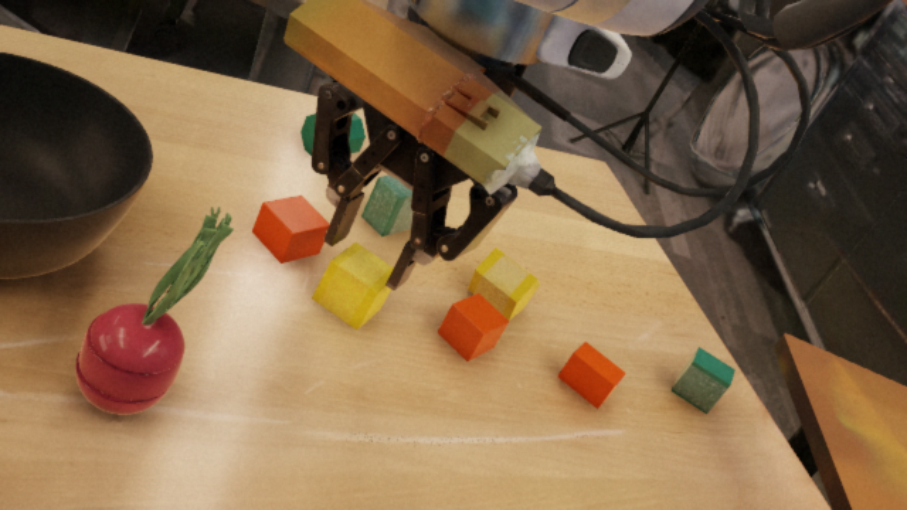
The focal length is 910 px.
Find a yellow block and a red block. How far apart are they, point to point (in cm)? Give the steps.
Yellow block: at (349, 291), depth ≈ 60.6 cm
Red block: at (281, 228), depth ≈ 62.5 cm
Offset across the image ≈ 6.4 cm
Depth offset = 62.5 − 60.6 = 1.9 cm
Straight-line distance = √(offset across the image² + depth offset²) = √(6.4² + 1.9²) = 6.7 cm
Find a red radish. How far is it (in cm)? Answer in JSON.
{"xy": [108, 369], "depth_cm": 45.5}
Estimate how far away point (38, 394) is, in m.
0.47
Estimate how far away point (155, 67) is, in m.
0.76
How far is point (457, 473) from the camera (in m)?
0.55
